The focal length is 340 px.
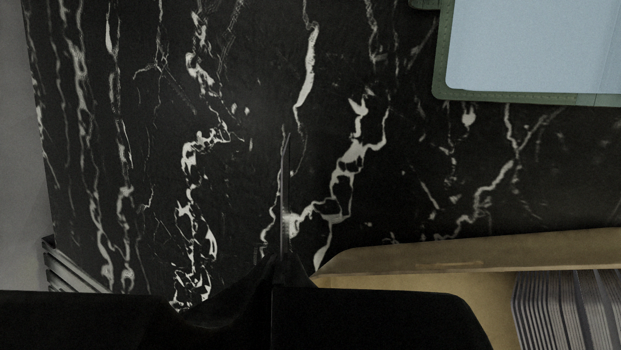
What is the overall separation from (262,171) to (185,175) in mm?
83

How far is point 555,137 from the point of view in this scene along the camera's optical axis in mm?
150

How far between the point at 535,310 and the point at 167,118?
269mm

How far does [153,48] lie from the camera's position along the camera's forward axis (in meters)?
0.264

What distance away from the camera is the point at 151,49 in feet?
0.871

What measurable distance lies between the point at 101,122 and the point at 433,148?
307mm

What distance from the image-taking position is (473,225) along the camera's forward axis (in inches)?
6.94

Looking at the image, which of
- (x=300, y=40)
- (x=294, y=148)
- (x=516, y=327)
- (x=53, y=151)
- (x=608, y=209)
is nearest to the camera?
(x=516, y=327)

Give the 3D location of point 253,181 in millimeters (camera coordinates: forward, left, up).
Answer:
(245, 42, -4)

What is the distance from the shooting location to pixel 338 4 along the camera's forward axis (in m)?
0.183

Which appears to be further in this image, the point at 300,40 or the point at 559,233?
the point at 300,40

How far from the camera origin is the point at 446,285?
189 millimetres

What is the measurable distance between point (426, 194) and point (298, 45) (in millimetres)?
114

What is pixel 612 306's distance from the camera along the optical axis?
108 mm

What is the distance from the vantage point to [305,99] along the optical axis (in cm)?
20.8

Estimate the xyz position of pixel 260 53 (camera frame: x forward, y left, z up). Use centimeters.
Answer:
(21.6, 3.2, 7.8)

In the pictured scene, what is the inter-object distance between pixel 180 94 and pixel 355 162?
152mm

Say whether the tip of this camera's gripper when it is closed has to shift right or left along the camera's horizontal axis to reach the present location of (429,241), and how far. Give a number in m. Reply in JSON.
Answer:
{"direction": "right", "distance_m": 0.077}

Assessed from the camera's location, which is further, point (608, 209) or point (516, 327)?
point (608, 209)

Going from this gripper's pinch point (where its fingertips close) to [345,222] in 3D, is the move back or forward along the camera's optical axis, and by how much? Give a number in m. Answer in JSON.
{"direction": "forward", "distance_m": 0.073}

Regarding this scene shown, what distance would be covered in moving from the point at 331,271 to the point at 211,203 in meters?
0.136

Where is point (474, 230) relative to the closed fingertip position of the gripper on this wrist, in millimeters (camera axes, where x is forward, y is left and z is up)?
(34, -97, 1)

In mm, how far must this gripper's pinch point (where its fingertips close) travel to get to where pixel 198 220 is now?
169

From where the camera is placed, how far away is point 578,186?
15.0 cm

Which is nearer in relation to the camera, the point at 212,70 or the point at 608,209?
the point at 608,209

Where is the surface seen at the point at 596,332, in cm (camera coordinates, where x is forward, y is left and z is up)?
(11.0, -9.4, -5.2)

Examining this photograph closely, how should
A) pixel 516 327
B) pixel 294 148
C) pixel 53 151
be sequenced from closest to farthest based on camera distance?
1. pixel 516 327
2. pixel 294 148
3. pixel 53 151
